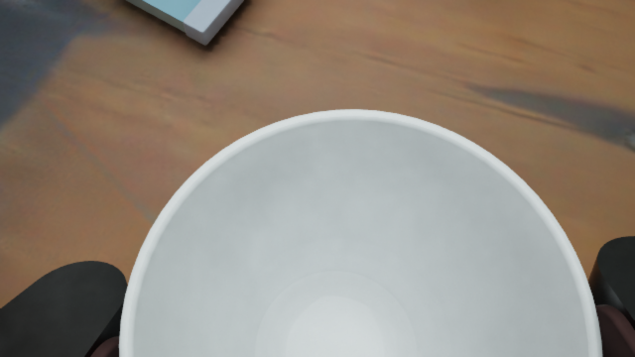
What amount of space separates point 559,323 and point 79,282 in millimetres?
97

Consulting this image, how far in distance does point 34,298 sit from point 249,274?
6.1 cm

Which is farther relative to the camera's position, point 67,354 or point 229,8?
point 229,8

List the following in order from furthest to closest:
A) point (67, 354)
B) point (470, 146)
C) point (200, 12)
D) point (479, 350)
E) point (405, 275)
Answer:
1. point (200, 12)
2. point (405, 275)
3. point (479, 350)
4. point (470, 146)
5. point (67, 354)

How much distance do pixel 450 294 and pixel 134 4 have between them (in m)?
0.202

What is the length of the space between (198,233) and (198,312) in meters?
0.023

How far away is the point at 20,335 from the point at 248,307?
72 millimetres

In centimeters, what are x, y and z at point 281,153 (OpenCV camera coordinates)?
(-0.8, -0.6, 12.3)

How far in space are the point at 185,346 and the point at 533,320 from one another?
0.076 m

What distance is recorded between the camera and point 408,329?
6.71 inches

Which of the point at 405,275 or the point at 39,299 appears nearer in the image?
the point at 39,299

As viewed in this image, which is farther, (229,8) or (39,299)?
(229,8)

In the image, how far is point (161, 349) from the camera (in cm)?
11.0

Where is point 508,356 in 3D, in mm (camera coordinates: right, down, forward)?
(44, 41, 127)

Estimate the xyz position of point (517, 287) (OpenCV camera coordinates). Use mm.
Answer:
(45, 24, 124)

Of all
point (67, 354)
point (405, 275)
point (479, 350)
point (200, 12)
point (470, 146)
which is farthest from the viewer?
point (200, 12)

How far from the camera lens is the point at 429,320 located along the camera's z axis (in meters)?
0.165

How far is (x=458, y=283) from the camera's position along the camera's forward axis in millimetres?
148

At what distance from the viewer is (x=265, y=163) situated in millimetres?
123

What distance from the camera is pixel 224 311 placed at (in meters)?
0.150

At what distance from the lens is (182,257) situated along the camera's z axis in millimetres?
117

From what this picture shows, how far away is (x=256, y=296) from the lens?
0.541 ft

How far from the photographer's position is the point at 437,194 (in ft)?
0.436
